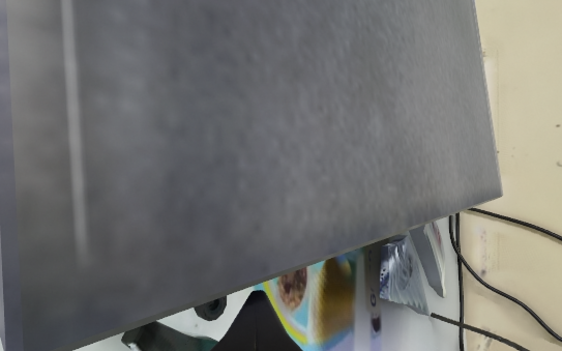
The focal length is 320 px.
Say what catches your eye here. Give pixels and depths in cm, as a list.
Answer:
- grey angular slab (404, 268): 33.0 cm
- long dark cable (514, 345): 32.1 cm

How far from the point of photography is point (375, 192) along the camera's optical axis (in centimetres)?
13.2

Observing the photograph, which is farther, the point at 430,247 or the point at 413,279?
the point at 430,247

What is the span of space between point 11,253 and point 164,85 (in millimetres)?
42

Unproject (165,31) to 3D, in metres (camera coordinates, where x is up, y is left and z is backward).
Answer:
(0.033, 0.027, -0.071)

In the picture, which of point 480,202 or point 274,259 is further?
point 480,202

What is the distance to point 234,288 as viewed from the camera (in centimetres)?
7.8

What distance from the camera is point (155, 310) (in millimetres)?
63

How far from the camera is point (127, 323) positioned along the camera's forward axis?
2.32 inches

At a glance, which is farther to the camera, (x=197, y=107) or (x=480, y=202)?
(x=480, y=202)

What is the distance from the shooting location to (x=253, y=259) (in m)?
0.082

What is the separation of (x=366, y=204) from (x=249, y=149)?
0.201 feet

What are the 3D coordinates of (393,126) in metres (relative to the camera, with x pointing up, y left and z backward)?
(0.023, -0.053, -0.151)

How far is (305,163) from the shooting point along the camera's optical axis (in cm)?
10.2

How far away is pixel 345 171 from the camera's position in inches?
4.63

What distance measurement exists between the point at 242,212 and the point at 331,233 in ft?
0.127

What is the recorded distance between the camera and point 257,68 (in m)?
0.091

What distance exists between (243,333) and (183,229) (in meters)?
0.029
